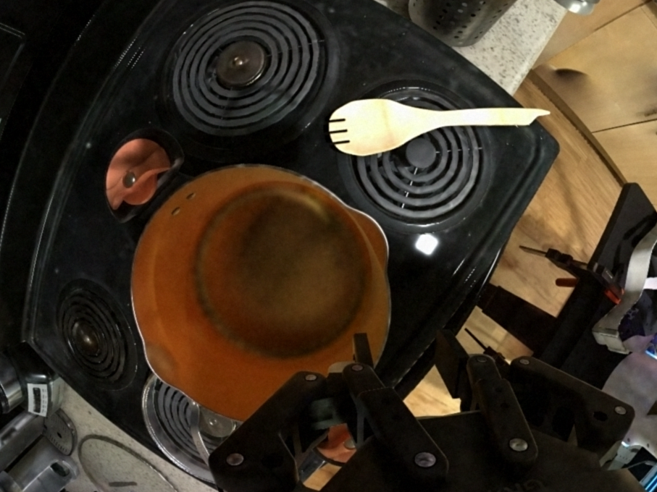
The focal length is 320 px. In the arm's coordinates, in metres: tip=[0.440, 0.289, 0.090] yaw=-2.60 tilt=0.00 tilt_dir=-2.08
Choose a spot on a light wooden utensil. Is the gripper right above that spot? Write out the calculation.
Light wooden utensil: pixel (375, 124)
Going straight down, the gripper lands at: (370, 273)
Offset right in the picture ≈ 0.007 m
Offset up in the picture ≈ 0.166 m
Picture right, in the arm's axes = (cos(yaw), sin(yaw)) = (cos(-2.60), sin(-2.60)) = (-0.857, -0.516)
Picture up, in the arm's axes = (-sin(yaw), cos(yaw)) = (0.516, -0.857)
Move = offset right × picture right + offset up × picture up = 0.007 × (-0.857, -0.516) + 0.166 × (0.516, -0.857) = (0.080, -0.146) m
Goal = tip + move = (0.440, 0.289) + (0.080, -0.146) = (0.520, 0.143) m
Length of the move = √(0.080² + (-0.146)²) = 0.166 m
Lined up (within 0.02 m)? 0.166 ≥ 0.02, so no
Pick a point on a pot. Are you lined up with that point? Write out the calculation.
Pot: pixel (243, 310)
Going straight down, the gripper lands at: (370, 273)
Offset right in the picture ≈ -0.152 m
Offset up in the picture ≈ -0.045 m
Picture right, in the arm's axes = (cos(yaw), sin(yaw)) = (cos(-2.60), sin(-2.60)) = (-0.857, -0.516)
Picture up, in the arm's axes = (-sin(yaw), cos(yaw)) = (0.516, -0.857)
Move = offset right × picture right + offset up × picture up = -0.152 × (-0.857, -0.516) + (-0.045) × (0.516, -0.857) = (0.107, 0.117) m
Goal = tip + move = (0.440, 0.289) + (0.107, 0.117) = (0.547, 0.406) m
Length of the move = √(0.107² + 0.117²) = 0.159 m
Lined up (within 0.02 m)? 0.159 ≥ 0.02, so no
